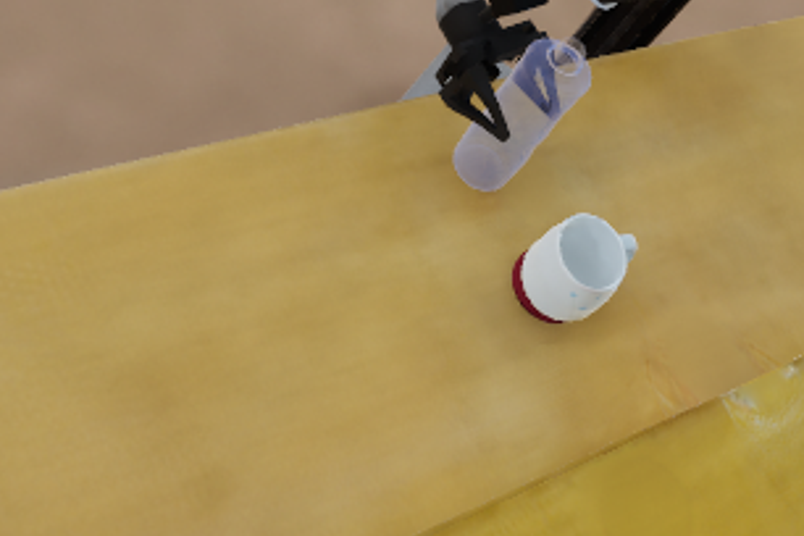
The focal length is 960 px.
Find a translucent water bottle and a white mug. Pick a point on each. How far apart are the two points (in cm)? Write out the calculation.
Translucent water bottle: at (526, 109), depth ≈ 93.2 cm
White mug: at (558, 258), depth ≈ 94.8 cm
Difference across the image ≈ 15.0 cm
Depth difference = 94.8 - 93.2 = 1.6 cm
Total distance = √(difference across the image² + depth difference²) = √(15.0² + 1.6²) = 15.1 cm
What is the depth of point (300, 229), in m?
0.986
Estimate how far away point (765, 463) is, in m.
0.987
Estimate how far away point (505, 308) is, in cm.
102.6
